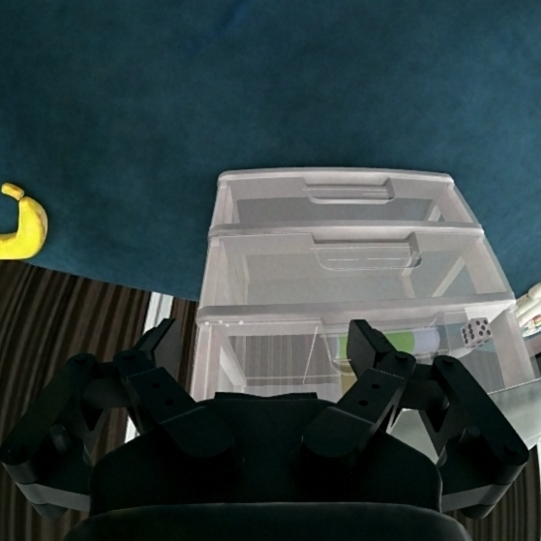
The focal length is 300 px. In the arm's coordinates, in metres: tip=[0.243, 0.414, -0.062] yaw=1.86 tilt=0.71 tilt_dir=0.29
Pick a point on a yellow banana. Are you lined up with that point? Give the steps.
Yellow banana: at (3, 250)
Going straight down, the gripper lands at: (264, 320)
Gap right in the image ≈ -0.311 m
Gap up in the image ≈ -0.058 m (measured parallel to the ground, though from here the point appears above the landing spot)
Image right, in the arm's axes = (cos(yaw), sin(yaw)) = (cos(1.86), sin(1.86)) = (-0.285, 0.958)
Image up, in the arm's axes = (-sin(yaw), cos(yaw)) = (-0.958, -0.285)
Move = gap right × image right + gap up × image up = -0.311 × (-0.285, 0.958) + (-0.058) × (-0.958, -0.285) = (0.144, -0.281) m
New position = tip + move = (0.243, 0.414) + (0.144, -0.281) = (0.387, 0.133) m
Distance to move = √(0.144² + (-0.281)²) = 0.316 m
Lined up (within 0.02 m)? 0.316 ≥ 0.02, so no
